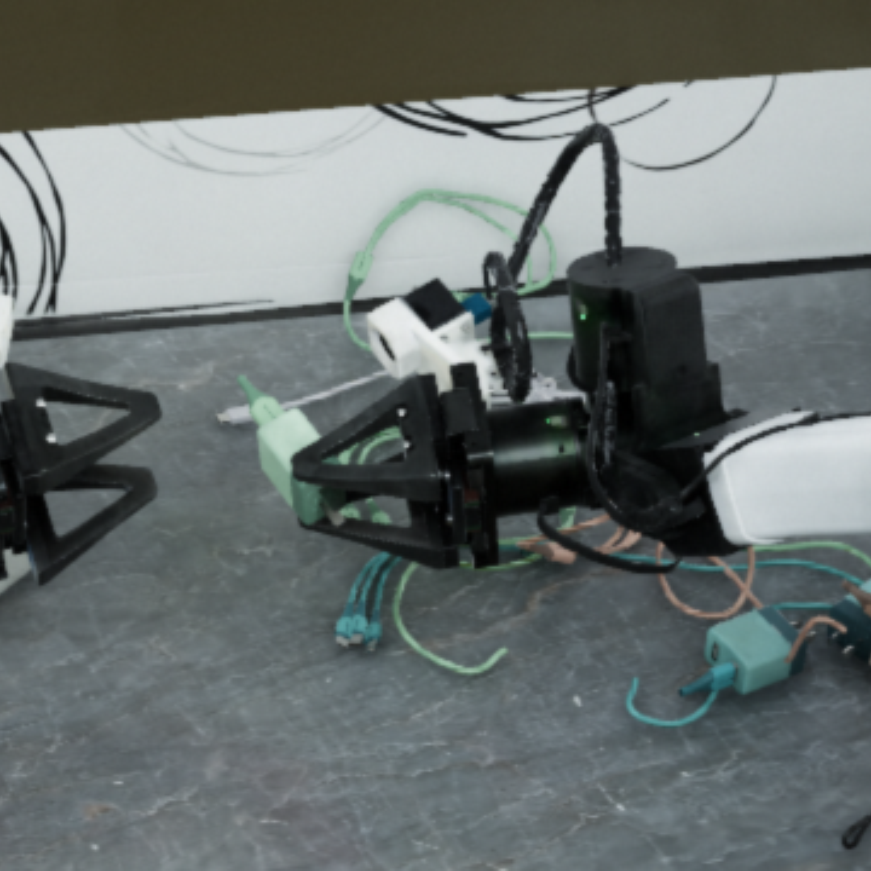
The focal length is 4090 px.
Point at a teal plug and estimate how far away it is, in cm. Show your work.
Location: (748, 639)
Edges: (730, 619), (756, 689)
Size in pixels = √((756 - 730)² + (689 - 619)²) = 75 px
Physical size ≈ 4.4 cm
Distance = focal length · physical size / size in pixels = 4090 · 4.4 / 75 = 239.9 cm
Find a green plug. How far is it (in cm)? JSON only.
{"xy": [284, 434], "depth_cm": 212.4}
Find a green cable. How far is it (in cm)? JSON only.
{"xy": [366, 257], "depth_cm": 265.1}
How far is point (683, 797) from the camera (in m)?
2.30
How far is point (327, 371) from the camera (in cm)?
259.2
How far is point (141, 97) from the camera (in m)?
1.26
